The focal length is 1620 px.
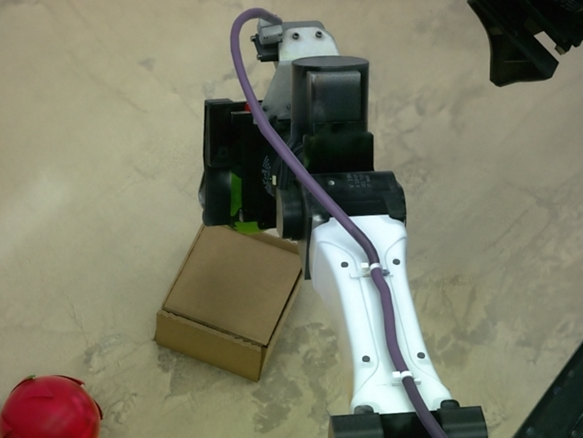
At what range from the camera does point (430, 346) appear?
1513 mm

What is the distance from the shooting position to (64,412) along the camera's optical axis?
135.1 centimetres

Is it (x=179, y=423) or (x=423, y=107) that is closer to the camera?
(x=179, y=423)

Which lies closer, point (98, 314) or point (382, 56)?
point (98, 314)

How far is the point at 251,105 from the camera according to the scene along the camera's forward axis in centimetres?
107.9

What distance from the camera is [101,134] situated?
161.6cm

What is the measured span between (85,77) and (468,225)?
418 mm

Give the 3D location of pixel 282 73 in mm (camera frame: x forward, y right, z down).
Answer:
(1242, -7, -112)

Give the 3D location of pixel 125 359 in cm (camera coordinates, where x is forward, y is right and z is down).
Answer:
(147.9, -15.2, 12.8)

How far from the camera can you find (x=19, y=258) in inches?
60.19

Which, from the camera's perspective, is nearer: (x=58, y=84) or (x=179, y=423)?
(x=179, y=423)

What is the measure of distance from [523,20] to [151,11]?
49.1 centimetres

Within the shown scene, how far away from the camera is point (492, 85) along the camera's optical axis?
169.2 centimetres

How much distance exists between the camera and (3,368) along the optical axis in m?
1.46

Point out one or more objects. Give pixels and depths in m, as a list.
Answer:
- brown cardboard box (219, 315): 1.444 m

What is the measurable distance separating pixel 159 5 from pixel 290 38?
1.611 ft

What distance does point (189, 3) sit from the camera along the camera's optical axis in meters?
1.72

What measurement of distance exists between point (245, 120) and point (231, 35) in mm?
145
